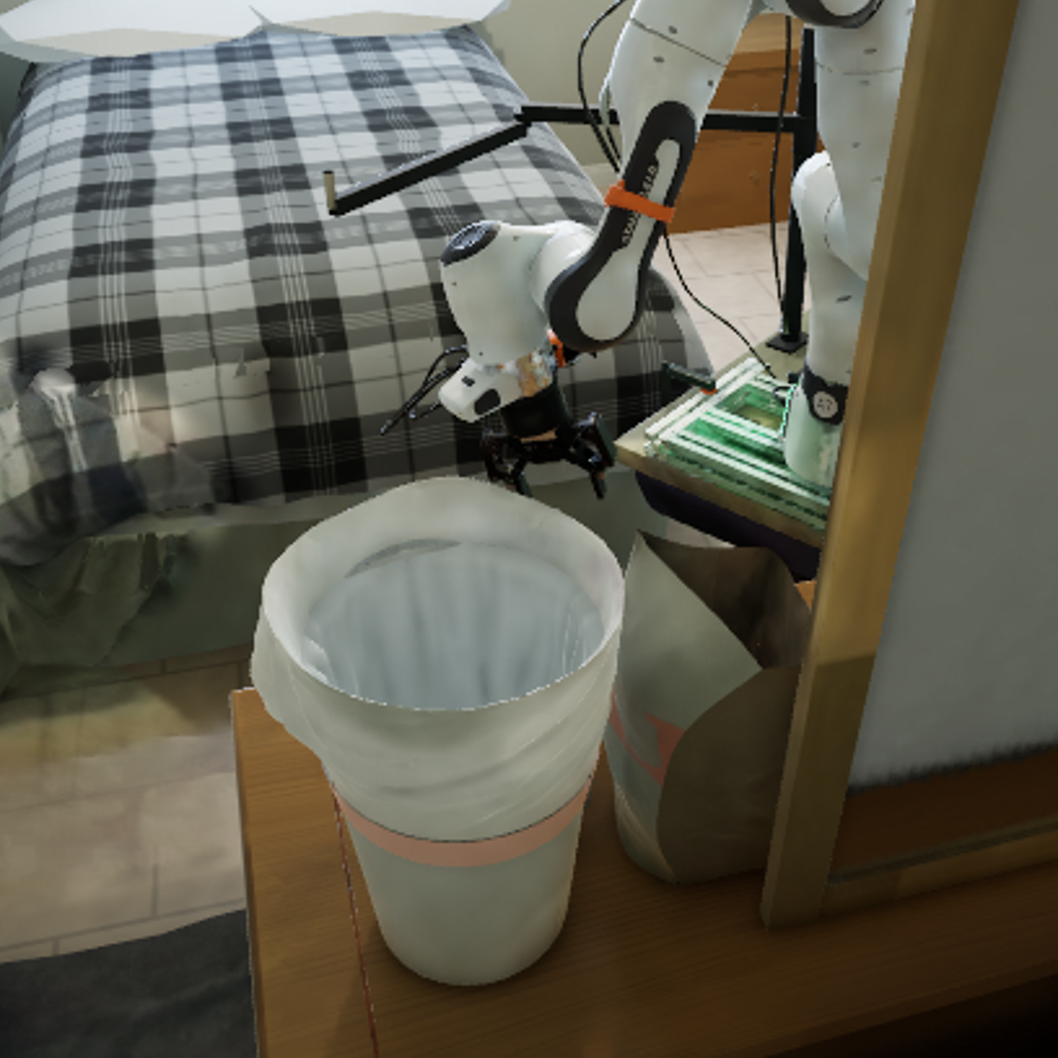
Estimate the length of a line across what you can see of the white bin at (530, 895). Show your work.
True span ≈ 14.7 cm
Edge pixels: (373, 902), (570, 894)
Span in the image = √((570 − 373)² + (902 − 894)²) = 197 px
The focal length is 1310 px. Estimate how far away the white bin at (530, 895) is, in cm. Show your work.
Distance = focal length × true span ÷ span in the image = 1310 × 14.7 ÷ 197 = 97.8 cm
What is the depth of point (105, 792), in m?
2.296
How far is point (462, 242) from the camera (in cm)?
134.4
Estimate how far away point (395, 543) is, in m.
0.992
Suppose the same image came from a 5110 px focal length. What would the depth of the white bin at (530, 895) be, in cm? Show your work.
Distance = focal length × true span ÷ span in the image = 5110 × 14.7 ÷ 197 = 381.3 cm
